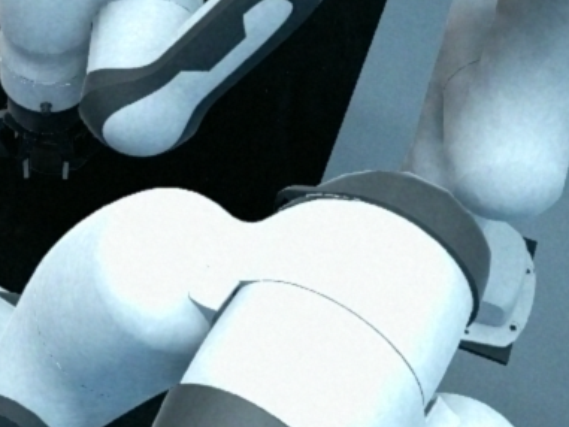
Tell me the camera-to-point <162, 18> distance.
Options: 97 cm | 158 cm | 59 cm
97 cm
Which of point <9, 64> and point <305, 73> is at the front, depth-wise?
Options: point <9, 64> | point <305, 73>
point <9, 64>
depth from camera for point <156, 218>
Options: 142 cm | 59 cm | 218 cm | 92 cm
59 cm
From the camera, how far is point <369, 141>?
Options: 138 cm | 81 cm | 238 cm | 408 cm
238 cm
